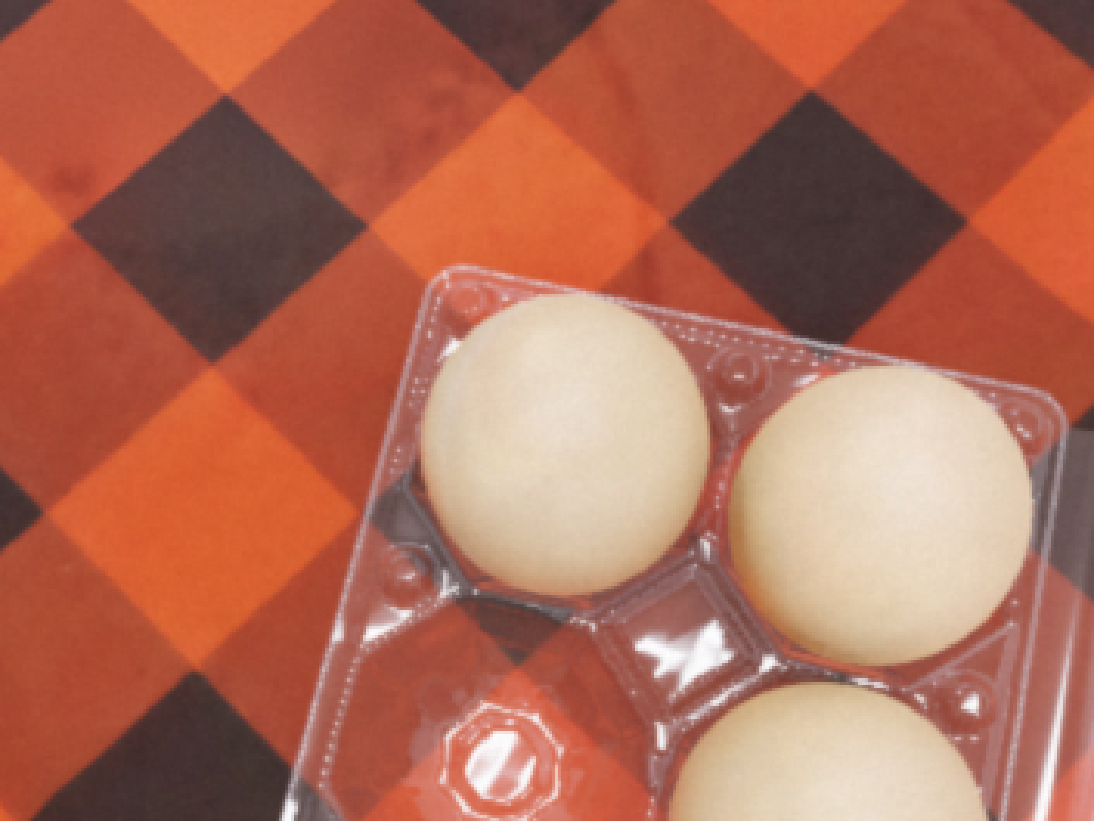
The z-distance from the camera to the egg near [835, 491] is 167 mm.
The span of the egg near [835, 491] from edge to edge is 43 mm.
